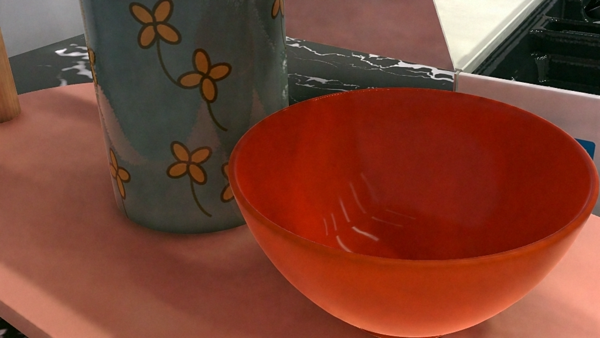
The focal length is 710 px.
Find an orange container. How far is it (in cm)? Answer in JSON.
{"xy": [375, 237], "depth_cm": 27.0}
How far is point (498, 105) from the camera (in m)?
0.26
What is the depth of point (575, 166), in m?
0.22
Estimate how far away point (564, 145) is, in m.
0.23
